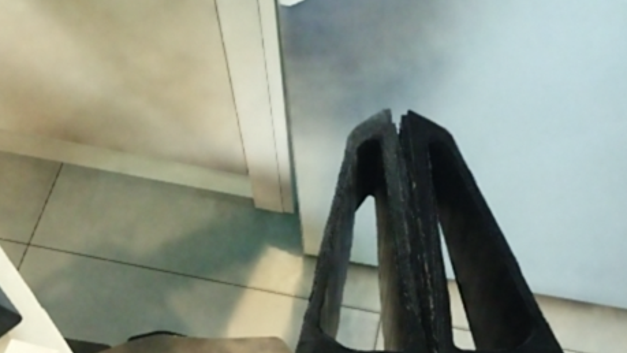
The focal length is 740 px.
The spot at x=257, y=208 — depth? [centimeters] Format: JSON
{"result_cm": 128.0}
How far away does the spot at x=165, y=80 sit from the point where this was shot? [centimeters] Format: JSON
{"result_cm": 101.9}
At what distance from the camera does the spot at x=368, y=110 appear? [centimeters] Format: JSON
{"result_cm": 83.0}
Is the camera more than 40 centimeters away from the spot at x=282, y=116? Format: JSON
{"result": true}
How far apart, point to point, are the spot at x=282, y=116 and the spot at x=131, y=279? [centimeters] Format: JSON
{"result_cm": 40.2}
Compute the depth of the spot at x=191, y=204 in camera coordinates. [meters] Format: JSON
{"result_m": 1.287}
